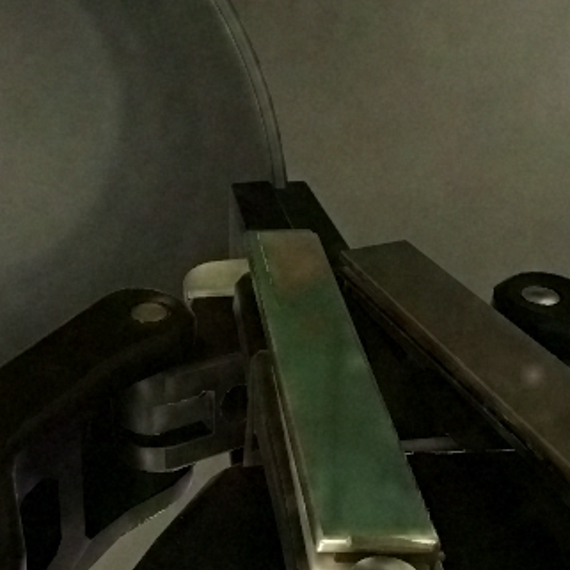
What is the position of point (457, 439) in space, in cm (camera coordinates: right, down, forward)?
(1.7, 1.6, 10.5)

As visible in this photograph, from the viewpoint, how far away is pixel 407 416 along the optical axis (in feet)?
0.385

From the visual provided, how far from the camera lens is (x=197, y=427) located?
128 mm

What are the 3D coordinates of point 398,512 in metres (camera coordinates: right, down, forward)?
(0.008, 0.017, 0.080)

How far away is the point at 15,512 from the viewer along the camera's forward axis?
0.088 m

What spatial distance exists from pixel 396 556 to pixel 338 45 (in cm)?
26.1

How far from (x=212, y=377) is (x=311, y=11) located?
217mm

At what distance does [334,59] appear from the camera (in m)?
0.321

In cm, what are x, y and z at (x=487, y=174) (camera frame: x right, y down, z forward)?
(7.0, -4.0, 34.2)

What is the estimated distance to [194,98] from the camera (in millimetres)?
204

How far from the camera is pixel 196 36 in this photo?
0.189m

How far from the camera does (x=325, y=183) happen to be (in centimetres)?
34.2

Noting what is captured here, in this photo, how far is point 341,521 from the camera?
0.078m

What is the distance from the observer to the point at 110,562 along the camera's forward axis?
42.4cm
